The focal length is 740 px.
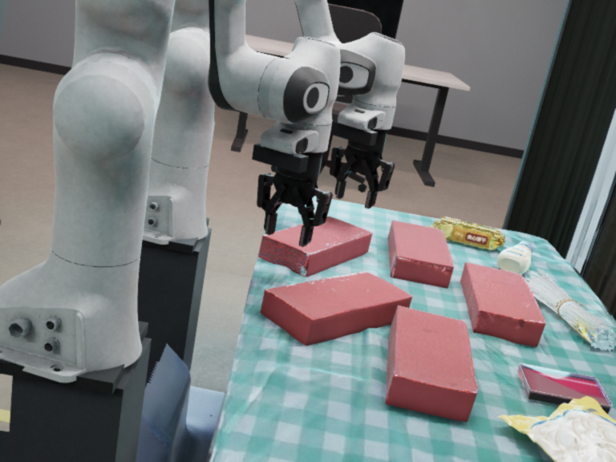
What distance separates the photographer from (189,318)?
1455mm

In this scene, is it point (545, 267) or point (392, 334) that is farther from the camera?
point (545, 267)

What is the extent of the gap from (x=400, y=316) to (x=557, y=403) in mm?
262

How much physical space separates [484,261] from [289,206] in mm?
469

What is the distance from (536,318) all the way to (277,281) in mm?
453

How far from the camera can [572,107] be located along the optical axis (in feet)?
7.264

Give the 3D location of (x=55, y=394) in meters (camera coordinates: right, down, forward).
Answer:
(-0.318, 0.206, 0.937)

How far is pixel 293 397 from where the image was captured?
0.978 m

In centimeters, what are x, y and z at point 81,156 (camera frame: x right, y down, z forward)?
(-24.2, -8.0, 79.4)

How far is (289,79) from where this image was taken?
43.25 inches

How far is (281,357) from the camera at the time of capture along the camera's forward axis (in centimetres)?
107.1

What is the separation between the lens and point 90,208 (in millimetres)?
867

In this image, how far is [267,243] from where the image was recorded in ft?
4.627

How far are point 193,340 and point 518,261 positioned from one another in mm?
715

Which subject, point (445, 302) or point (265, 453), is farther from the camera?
point (445, 302)

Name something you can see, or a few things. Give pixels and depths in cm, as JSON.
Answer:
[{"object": "red brick", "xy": [432, 358], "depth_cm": 106.0}, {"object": "golden snack pack", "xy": [459, 229], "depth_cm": 172.4}, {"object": "cream mayonnaise bottle", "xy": [505, 260], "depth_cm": 159.7}]

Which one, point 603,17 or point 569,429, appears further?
point 603,17

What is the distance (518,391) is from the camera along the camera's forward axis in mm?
1115
